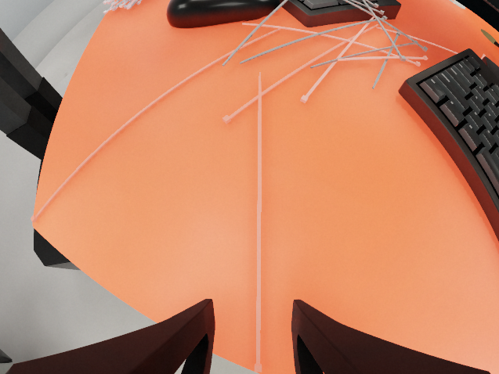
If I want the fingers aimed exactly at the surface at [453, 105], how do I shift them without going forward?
Right by 0.148 m, up by 0.108 m.
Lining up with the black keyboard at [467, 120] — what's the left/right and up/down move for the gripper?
Right by 0.163 m, up by 0.099 m.
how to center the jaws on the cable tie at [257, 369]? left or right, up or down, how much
Right by 0.002 m, down by 0.048 m.
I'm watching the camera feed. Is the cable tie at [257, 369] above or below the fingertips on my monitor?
Below.
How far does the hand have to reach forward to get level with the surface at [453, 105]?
0.068 m.
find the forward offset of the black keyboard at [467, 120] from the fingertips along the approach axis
0.067 m.
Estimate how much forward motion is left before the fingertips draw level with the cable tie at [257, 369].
0.010 m.
